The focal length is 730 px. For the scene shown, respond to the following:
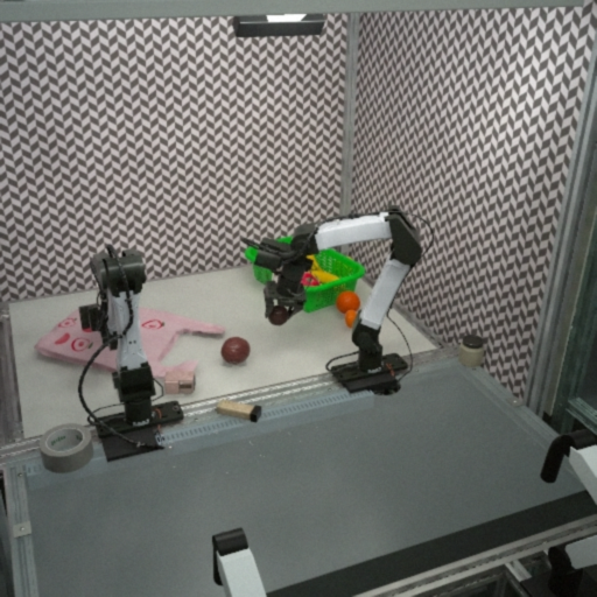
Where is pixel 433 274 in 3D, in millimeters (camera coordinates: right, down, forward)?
(398, -71, 2148)

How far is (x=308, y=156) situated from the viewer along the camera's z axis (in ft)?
8.063

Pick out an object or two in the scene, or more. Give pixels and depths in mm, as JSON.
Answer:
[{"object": "beige jar", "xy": [466, 358], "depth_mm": 1944}, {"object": "dark reddish-brown fruit", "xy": [238, 352], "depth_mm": 1908}, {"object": "pink small box", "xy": [175, 383], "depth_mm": 1803}, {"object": "orange fake orange", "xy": [342, 303], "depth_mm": 2166}, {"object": "beige bottle", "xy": [233, 408], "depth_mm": 1731}]

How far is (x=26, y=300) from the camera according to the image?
7.462ft

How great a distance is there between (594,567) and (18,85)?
2.279m

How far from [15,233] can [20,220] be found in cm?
4.3

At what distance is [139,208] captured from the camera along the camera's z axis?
2.306m

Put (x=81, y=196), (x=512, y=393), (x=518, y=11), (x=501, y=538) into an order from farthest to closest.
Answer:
1. (x=81, y=196)
2. (x=512, y=393)
3. (x=518, y=11)
4. (x=501, y=538)

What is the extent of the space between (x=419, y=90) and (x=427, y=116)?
0.080 meters

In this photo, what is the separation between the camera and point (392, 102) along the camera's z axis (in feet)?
7.166

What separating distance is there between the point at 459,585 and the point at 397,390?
0.657 m

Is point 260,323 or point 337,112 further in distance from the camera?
point 337,112

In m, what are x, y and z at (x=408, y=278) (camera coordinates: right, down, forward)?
(0.347, -0.064, 2.286)

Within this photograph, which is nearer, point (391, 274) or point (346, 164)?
point (391, 274)

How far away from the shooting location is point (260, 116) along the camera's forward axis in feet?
7.639

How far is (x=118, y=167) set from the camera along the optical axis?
2.224m

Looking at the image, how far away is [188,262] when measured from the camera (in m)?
2.452

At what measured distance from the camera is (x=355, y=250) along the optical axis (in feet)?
8.554
